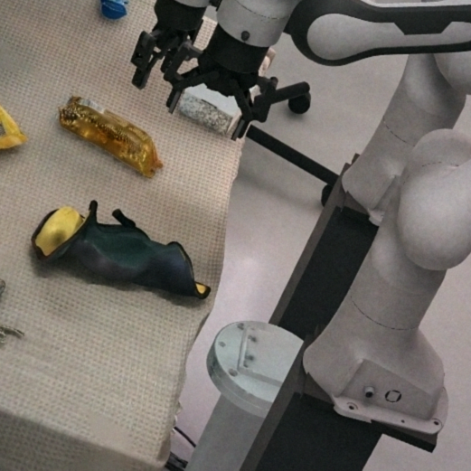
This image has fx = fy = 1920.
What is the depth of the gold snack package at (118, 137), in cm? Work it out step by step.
Actual size ≈ 17.9 cm
Edges: (65, 106), (163, 164)
Size in pixels = √((163 - 65)² + (164 - 106)²) = 114 px
Depth = focal length × actual size / size in pixels = 1920 × 17.9 / 114 = 301.5 cm
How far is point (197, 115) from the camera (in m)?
3.173
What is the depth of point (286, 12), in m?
2.449
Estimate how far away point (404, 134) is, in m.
3.067
